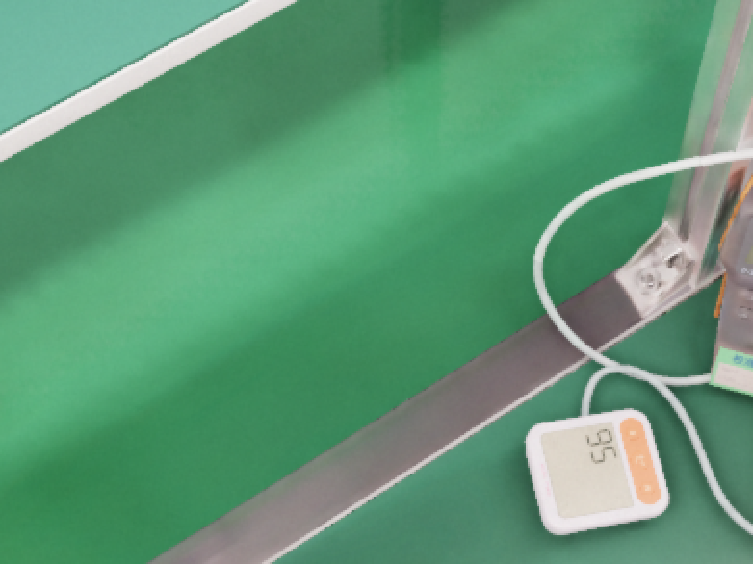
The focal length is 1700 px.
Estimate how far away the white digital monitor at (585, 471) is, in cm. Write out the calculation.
Physical span ≈ 8.0 cm
Endpoints: (533, 482), (658, 458)
Span in pixels = √((658 − 533)² + (482 − 458)²) = 127 px
Depth = focal length × physical span / span in pixels = 1700 × 8.0 / 127 = 107.1 cm
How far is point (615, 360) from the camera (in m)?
1.091
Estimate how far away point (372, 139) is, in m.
1.149
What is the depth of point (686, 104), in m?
1.170
